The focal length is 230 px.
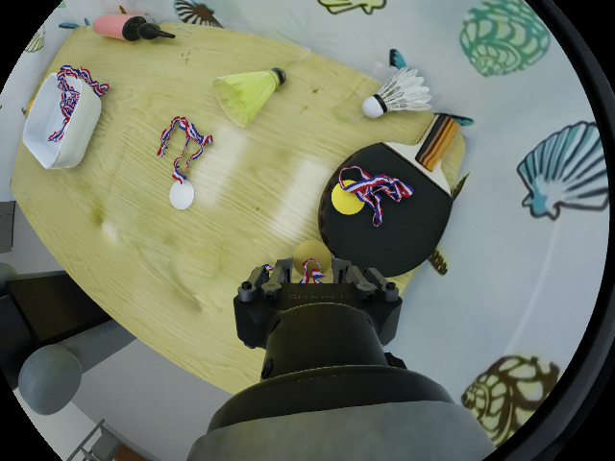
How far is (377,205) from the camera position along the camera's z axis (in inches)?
9.85

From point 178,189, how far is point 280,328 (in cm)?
25.9

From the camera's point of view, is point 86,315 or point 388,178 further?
point 86,315

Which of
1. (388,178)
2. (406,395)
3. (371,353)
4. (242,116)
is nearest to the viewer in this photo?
(406,395)

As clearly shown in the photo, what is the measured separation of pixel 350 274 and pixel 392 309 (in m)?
0.05

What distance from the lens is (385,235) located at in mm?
262

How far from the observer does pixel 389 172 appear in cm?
25.4

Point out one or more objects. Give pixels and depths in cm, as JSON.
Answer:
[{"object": "yellow shuttlecock", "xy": [240, 91], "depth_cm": 20.0}, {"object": "white shuttlecock", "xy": [379, 108], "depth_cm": 23.7}, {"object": "gold medal", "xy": [307, 251], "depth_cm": 23.0}, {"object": "striped medal ribbon", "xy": [192, 131], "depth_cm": 25.7}, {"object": "pink hand pump", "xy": [135, 35], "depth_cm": 22.0}]

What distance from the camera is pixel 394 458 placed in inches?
0.69

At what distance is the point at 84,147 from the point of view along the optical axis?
0.25 metres

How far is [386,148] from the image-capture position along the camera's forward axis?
0.823 feet

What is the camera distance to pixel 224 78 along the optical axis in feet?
0.64

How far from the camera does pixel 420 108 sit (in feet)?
0.76

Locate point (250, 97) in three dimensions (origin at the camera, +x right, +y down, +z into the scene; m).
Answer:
(-0.060, -0.139, 0.210)

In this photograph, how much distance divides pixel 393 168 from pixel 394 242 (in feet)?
0.29

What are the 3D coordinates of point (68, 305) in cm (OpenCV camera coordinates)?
(-46.0, 14.5, 25.7)

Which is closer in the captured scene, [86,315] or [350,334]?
[350,334]

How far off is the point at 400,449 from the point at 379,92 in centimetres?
30.0
